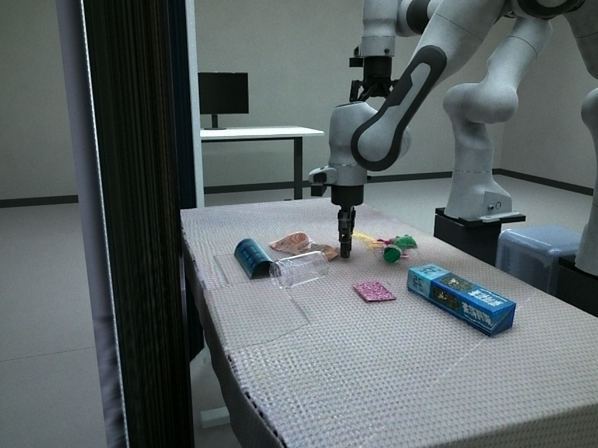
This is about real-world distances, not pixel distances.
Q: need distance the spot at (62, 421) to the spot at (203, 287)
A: 1094 millimeters.
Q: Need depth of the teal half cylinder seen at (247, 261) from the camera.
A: 1094 millimeters.
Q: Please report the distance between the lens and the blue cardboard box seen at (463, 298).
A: 856 millimeters.
